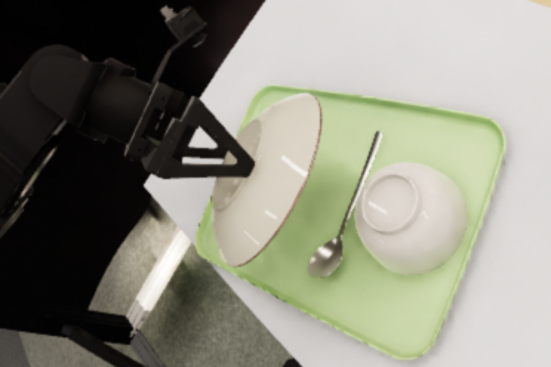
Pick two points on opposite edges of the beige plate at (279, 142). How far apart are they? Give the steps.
Physical size ≈ 16.9 cm
Edges: (223, 258), (303, 93)
Apparent size = √((303 − 223)² + (258 − 93)²) = 183 px
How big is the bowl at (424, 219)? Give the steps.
Physical size ≈ 11.0 cm
Edges: (359, 193), (460, 244)
Apparent size = √((460 − 359)² + (244 − 193)²) = 113 px
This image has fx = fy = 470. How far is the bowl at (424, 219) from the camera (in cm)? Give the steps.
Depth = focal length × physical size / apparent size = 470 × 11.0 / 113 = 45.8 cm
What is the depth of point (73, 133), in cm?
140.2
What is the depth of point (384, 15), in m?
0.586
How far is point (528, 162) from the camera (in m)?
0.429
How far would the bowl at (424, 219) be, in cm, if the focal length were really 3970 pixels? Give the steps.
Depth = focal length × physical size / apparent size = 3970 × 11.0 / 113 = 386.5 cm
